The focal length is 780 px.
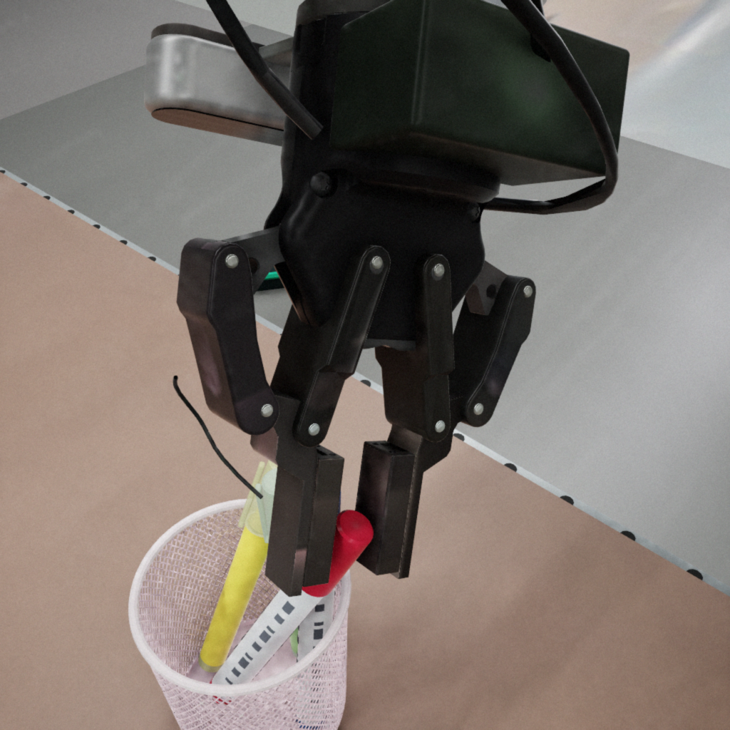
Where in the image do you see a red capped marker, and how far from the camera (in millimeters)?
(268,628), 314 millimeters

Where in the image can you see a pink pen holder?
(184, 701)

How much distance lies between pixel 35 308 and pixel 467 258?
17.31 inches

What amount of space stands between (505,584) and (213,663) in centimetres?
15.8

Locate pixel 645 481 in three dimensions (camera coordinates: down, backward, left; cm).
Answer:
(20.8, -139.1, -50.1)

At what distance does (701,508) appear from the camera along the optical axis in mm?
1346

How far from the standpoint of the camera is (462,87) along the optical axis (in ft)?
0.656

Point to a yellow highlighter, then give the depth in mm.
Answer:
(255,550), 338 mm

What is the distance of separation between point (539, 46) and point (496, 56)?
0.012 meters

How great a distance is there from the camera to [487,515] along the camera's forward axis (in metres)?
0.456

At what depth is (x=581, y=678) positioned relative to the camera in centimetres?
38.2

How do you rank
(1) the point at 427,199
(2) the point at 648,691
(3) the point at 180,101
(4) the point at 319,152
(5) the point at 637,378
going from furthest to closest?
1. (5) the point at 637,378
2. (2) the point at 648,691
3. (3) the point at 180,101
4. (1) the point at 427,199
5. (4) the point at 319,152

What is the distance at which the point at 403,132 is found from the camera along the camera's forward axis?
20.0 cm

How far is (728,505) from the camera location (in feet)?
4.433

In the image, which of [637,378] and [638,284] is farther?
[638,284]

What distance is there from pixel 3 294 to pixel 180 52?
0.407 meters

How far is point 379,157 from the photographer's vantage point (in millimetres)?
229

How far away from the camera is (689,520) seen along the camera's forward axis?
1327 millimetres

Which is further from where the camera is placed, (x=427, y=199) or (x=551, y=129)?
(x=427, y=199)

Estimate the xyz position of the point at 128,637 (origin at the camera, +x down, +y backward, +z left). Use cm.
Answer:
(14.0, -40.0, 12.2)
